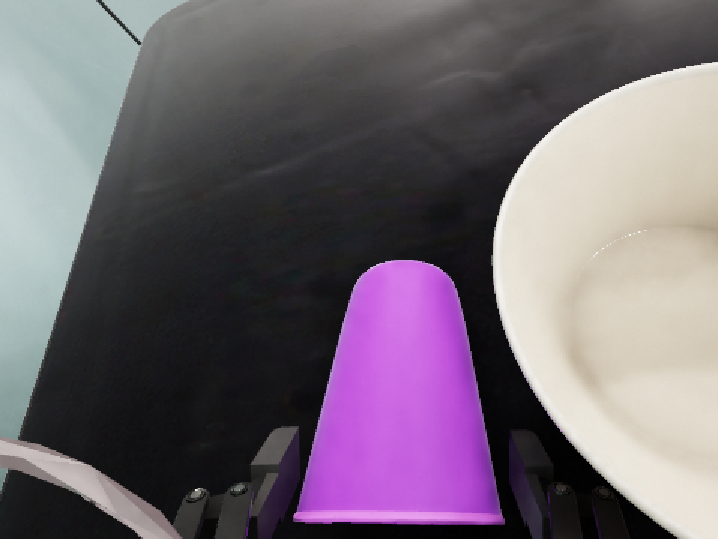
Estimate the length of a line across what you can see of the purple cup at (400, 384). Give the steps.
True size ~ 8.1 cm
Endpoints: (398, 523), (402, 259)
Apparent size = sqrt((402 - 398)**2 + (523 - 259)**2) = 264 px
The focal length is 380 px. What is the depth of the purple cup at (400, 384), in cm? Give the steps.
Depth = focal length * true size / apparent size = 380 * 8.1 / 264 = 11.7 cm
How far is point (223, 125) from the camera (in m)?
0.32
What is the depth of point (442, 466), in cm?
10.3
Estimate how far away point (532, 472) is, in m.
0.11
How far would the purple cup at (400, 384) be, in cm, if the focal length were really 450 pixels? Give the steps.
Depth = focal length * true size / apparent size = 450 * 8.1 / 264 = 13.8 cm
